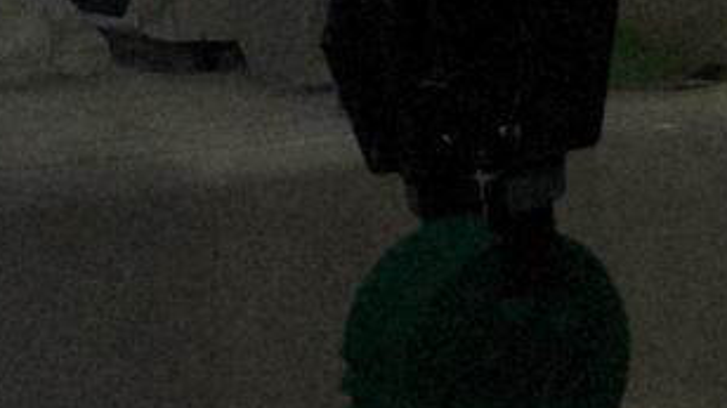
Query: Could you check if the surface at (449, 277) is closer to the camera than 80 centimeters?
(a) No
(b) Yes
Result: b
Query: State how much farther from the camera the surface at (69, 43) is than the surface at (539, 67).
(a) 113 centimeters
(b) 56 centimeters
Result: b
Query: How far is the surface at (539, 67) away from the surface at (494, 17)?
(a) 3 centimeters
(b) 7 centimeters
(c) 5 centimeters
Result: a
Query: Report the point-to-point distance between the surface at (612, 385) and the surface at (69, 43).
(a) 34 centimeters
(b) 60 centimeters
Result: b
Query: I'd like the distance from the camera to the surface at (494, 17).
(a) 56 centimeters
(b) 83 centimeters
(c) 38 centimeters
Result: c
